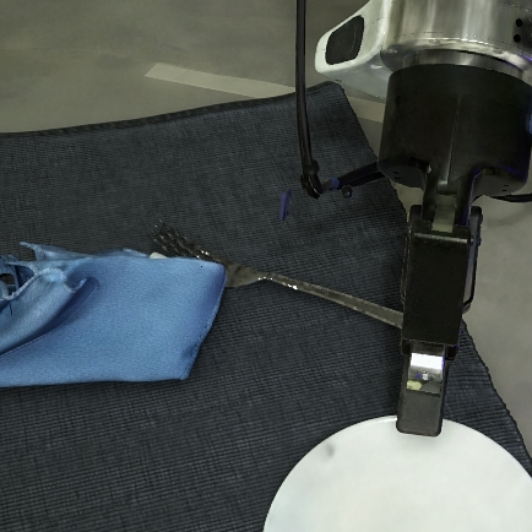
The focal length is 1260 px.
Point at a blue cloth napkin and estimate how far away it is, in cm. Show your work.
Pixel: (39, 318)
Endpoints: (83, 253), (88, 382)
Apparent span = sqrt((88 - 83)^2 + (382 - 253)^2) = 129 px
Physical span: about 7.5 cm
Distance from the camera = focal length * physical span / apparent span = 1260 * 7.5 / 129 = 73.3 cm
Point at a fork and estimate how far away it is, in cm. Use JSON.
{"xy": [237, 281], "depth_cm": 81.7}
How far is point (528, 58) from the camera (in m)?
0.60
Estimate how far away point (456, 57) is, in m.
0.60
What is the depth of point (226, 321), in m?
0.79
